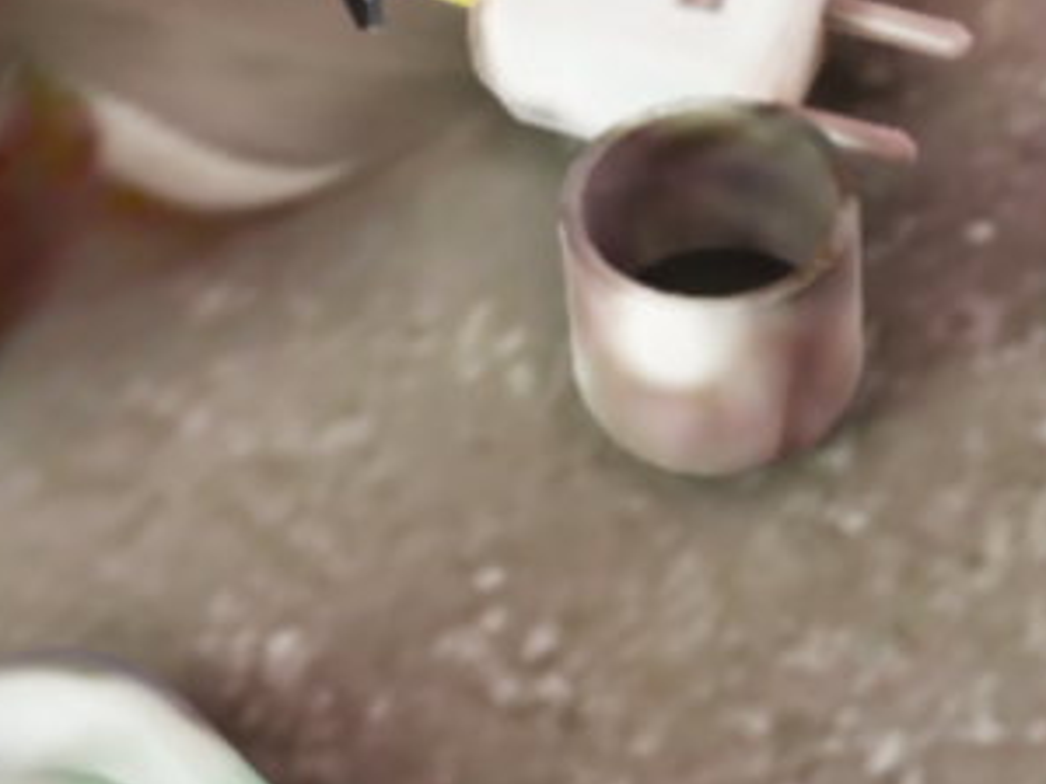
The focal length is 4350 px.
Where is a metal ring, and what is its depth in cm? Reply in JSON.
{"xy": [743, 344], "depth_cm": 42.9}
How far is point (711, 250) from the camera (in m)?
0.459
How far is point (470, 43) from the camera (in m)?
0.477
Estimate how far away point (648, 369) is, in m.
0.433
